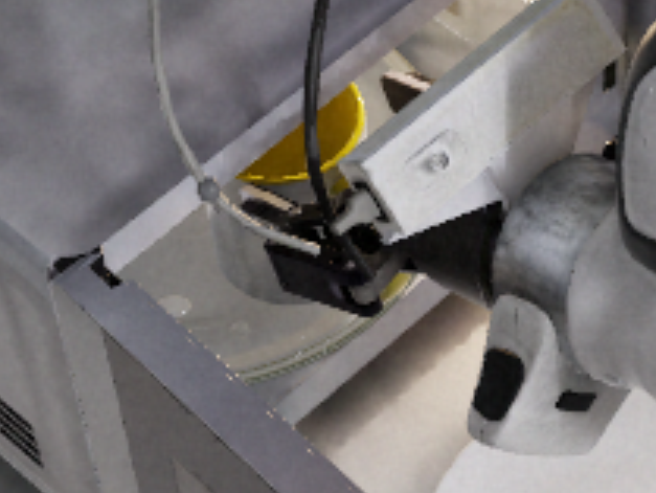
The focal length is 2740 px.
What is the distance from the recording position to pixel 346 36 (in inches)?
46.26

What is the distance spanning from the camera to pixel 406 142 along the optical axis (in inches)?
43.17

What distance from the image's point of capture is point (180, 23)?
1187mm

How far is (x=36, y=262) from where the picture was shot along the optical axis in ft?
3.683

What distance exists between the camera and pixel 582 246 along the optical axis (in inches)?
43.49

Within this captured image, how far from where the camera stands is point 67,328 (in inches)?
44.37

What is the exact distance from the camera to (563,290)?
43.67 inches

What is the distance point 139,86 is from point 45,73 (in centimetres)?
4.2

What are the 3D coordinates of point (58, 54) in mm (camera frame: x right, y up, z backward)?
(-116, 82, -1181)

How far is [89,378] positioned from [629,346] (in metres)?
0.226

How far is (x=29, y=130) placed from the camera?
1155 millimetres

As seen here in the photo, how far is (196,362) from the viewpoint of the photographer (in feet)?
3.521

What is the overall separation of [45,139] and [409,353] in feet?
0.984

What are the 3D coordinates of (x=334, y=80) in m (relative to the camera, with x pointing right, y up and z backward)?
(0.003, 0.073, -1.198)

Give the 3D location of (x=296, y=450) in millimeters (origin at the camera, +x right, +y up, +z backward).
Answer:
(-12, -78, -1044)
